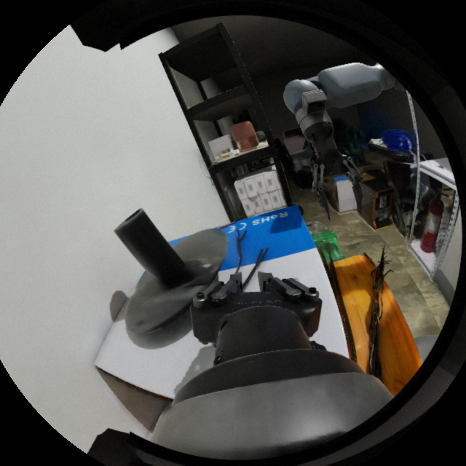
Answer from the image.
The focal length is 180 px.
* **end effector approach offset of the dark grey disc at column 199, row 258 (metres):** 0.043
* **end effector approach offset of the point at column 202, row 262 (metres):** 0.029
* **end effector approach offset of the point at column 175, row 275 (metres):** 0.029
